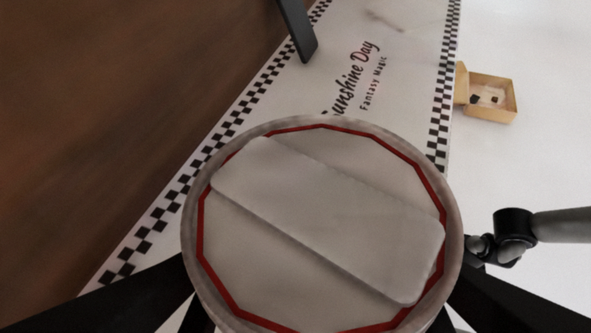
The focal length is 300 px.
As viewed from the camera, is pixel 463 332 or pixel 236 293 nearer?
pixel 236 293

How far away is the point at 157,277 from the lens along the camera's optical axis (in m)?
0.068

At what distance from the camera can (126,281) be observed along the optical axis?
0.066 m

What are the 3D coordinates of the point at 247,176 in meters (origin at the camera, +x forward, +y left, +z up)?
(0.078, 0.012, -0.003)

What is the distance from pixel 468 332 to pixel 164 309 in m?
1.115

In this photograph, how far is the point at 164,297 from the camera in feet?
0.221

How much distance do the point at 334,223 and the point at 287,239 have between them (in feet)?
0.036

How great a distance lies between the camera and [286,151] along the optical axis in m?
0.083

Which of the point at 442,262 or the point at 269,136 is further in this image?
the point at 269,136

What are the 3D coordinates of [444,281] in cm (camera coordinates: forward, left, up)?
(5.9, -2.9, -2.2)

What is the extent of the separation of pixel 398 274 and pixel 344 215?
0.054ft

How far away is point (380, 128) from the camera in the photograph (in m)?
0.088

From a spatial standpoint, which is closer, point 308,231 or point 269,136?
point 308,231

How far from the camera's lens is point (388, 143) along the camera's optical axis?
87 mm

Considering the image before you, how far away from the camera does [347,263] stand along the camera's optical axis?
6.2cm

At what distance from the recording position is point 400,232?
6.6 cm

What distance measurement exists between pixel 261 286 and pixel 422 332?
0.033 metres
